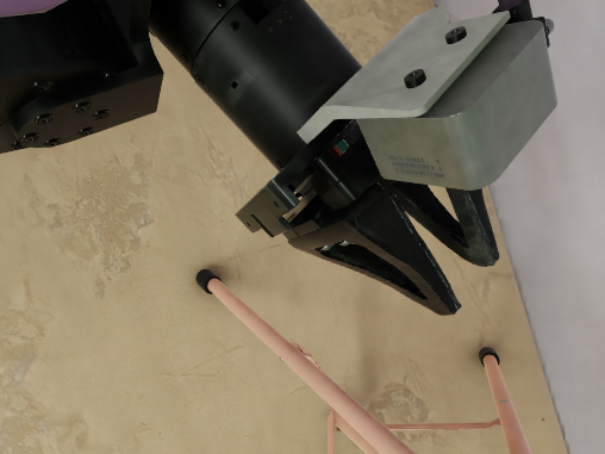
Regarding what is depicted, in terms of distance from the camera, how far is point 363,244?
183 millimetres

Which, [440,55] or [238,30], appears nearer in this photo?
[440,55]

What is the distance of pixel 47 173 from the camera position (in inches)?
16.85

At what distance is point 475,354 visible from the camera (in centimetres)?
51.0

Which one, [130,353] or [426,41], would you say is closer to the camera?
[426,41]

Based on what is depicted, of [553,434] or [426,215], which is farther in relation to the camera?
[553,434]

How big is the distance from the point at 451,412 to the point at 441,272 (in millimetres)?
359

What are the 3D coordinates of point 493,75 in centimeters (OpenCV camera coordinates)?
(4.7, -3.7, 11.9)

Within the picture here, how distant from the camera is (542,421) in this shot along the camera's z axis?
1.702ft

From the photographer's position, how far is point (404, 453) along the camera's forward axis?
234mm

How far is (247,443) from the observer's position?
441mm

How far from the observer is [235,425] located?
440mm

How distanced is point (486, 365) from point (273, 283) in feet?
0.735

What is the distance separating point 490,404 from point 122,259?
1.360 feet

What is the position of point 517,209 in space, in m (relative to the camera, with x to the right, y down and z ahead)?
(0.231, -0.019, 0.514)

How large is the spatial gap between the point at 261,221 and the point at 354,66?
0.240 feet

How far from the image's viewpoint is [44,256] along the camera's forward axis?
418 millimetres

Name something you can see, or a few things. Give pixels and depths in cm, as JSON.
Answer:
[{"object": "pink music stand", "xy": [373, 442], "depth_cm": 24.7}]
